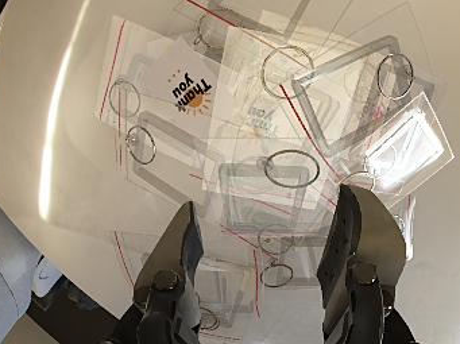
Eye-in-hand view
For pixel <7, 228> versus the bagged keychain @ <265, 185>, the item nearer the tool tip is the bagged keychain @ <265, 185>.
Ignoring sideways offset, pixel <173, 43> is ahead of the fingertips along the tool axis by 0.052 m.
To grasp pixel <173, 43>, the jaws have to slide left.
